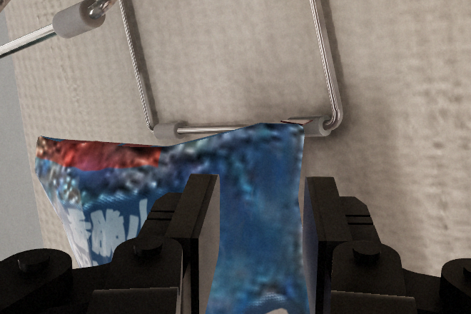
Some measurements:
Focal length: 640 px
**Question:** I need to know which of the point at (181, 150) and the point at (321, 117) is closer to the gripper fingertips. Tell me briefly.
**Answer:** Nearer: the point at (181, 150)

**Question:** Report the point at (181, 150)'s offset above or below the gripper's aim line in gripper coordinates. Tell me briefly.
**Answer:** You'd move 0.010 m down.

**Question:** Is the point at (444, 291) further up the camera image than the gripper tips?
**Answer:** No.

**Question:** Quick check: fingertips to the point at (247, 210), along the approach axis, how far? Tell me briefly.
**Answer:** The point at (247, 210) is 0.069 m ahead.

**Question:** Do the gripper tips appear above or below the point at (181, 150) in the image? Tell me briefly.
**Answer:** The gripper tips appear below the point at (181, 150) in the image.

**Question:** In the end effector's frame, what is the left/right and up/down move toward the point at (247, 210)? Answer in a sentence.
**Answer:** It's 0.006 m left and 0.028 m down in the gripper's frame.

